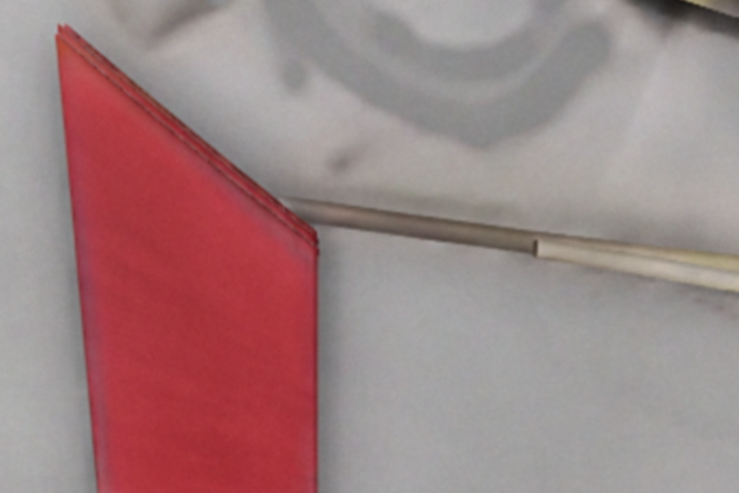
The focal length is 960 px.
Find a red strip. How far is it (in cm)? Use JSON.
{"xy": [174, 305], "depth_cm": 13.3}
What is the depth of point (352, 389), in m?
0.151
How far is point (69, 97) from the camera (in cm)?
12.3
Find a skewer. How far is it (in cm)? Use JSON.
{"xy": [555, 251], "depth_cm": 13.5}
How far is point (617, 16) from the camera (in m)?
0.131
